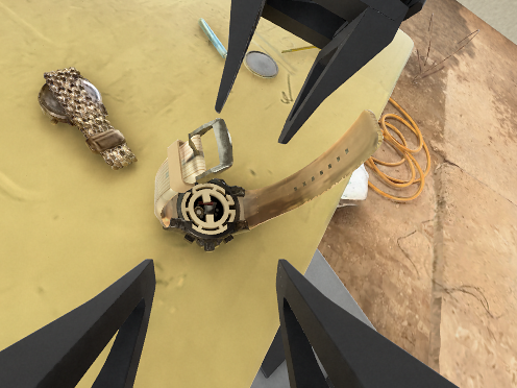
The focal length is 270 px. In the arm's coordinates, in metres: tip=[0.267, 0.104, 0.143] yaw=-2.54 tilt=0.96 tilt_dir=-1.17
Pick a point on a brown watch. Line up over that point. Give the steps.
Brown watch: at (60, 100)
Spot straight below the gripper: (192, 287)
Gap right in the picture ≈ -0.095 m
Gap up in the picture ≈ 0.106 m
Picture right, in the arm's axes = (cos(yaw), sin(yaw)) = (cos(-2.54), sin(-2.54)) = (-0.824, -0.566)
Picture up, in the arm's axes = (-sin(yaw), cos(yaw)) = (0.566, -0.824)
Move = gap right × picture right + gap up × picture up = -0.095 × (-0.824, -0.566) + 0.106 × (0.566, -0.824) = (0.138, -0.034) m
Goal = tip + move = (0.267, 0.104) + (0.138, -0.034) = (0.405, 0.070) m
Distance to move = √(0.138² + (-0.034)²) = 0.142 m
Lined up already (within 0.02 m)? 0.142 ≥ 0.02, so no
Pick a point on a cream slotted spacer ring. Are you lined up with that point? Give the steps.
Cream slotted spacer ring: at (185, 210)
Spot straight below the gripper: (192, 287)
Gap right in the picture ≈ -0.011 m
Gap up in the picture ≈ 0.043 m
Picture right, in the arm's axes = (cos(yaw), sin(yaw)) = (cos(-2.54), sin(-2.54)) = (-0.824, -0.566)
Picture up, in the arm's axes = (-sin(yaw), cos(yaw)) = (0.566, -0.824)
Move = gap right × picture right + gap up × picture up = -0.011 × (-0.824, -0.566) + 0.043 × (0.566, -0.824) = (0.033, -0.029) m
Goal = tip + move = (0.267, 0.104) + (0.033, -0.029) = (0.300, 0.075) m
Distance to move = √(0.033² + (-0.029)²) = 0.044 m
Lined up (within 0.02 m)? 0.044 ≥ 0.02, so no
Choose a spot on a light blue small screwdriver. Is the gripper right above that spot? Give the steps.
Light blue small screwdriver: at (203, 22)
Spot straight below the gripper: (192, 287)
Gap right in the picture ≈ -0.010 m (as if seen from straight overhead; perspective puts the point's pixel right of the landing spot)
Gap up in the picture ≈ 0.242 m
Picture right, in the arm's axes = (cos(yaw), sin(yaw)) = (cos(-2.54), sin(-2.54)) = (-0.824, -0.566)
Picture up, in the arm's axes = (-sin(yaw), cos(yaw)) = (0.566, -0.824)
Move = gap right × picture right + gap up × picture up = -0.010 × (-0.824, -0.566) + 0.242 × (0.566, -0.824) = (0.145, -0.194) m
Goal = tip + move = (0.267, 0.104) + (0.145, -0.194) = (0.412, -0.090) m
Distance to move = √(0.145² + (-0.194)²) = 0.242 m
Lined up (within 0.02 m)? 0.242 ≥ 0.02, so no
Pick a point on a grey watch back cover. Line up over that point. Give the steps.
Grey watch back cover: at (263, 62)
Spot straight below the gripper: (192, 287)
Gap right in the picture ≈ 0.054 m
Gap up in the picture ≈ 0.216 m
Picture right, in the arm's axes = (cos(yaw), sin(yaw)) = (cos(-2.54), sin(-2.54)) = (-0.824, -0.566)
Picture up, in the arm's axes = (-sin(yaw), cos(yaw)) = (0.566, -0.824)
Move = gap right × picture right + gap up × picture up = 0.054 × (-0.824, -0.566) + 0.216 × (0.566, -0.824) = (0.078, -0.209) m
Goal = tip + move = (0.267, 0.104) + (0.078, -0.209) = (0.345, -0.105) m
Distance to move = √(0.078² + (-0.209)²) = 0.223 m
Lined up already (within 0.02 m)? 0.223 ≥ 0.02, so no
